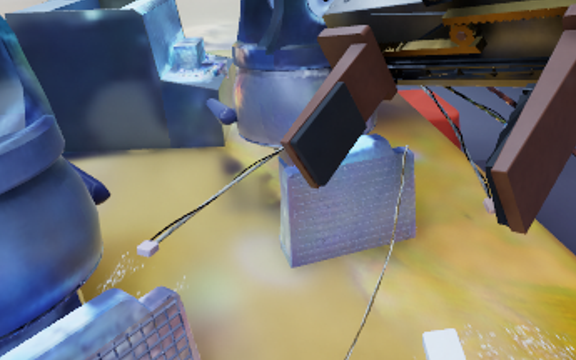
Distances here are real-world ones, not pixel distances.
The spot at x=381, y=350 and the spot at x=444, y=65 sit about one hundred fifty-one millimetres from each other.
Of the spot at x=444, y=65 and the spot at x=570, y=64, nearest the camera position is the spot at x=570, y=64.
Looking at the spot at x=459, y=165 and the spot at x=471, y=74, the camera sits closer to the spot at x=471, y=74.
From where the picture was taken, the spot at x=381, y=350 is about two hundred fifty-five millimetres away.
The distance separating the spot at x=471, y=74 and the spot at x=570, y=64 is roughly sixty-one millimetres.
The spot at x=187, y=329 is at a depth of two hundred fourteen millimetres.
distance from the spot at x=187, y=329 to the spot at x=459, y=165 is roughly three hundred nine millimetres
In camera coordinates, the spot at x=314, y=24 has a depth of three hundred fourteen millimetres.
